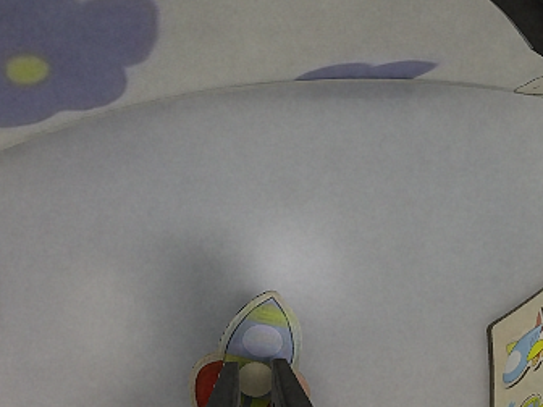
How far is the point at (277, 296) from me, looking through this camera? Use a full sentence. In this image, the depth of the point at (277, 296) is roughly 0.100 meters.
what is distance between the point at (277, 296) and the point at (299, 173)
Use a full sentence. The point at (299, 173) lies at a distance from the point at (277, 296) of about 0.084 meters.
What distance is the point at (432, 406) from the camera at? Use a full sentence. The z-distance from the camera to the point at (432, 406) is 0.136 meters.
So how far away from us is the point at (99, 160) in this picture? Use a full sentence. The point at (99, 160) sits 0.156 meters from the camera.
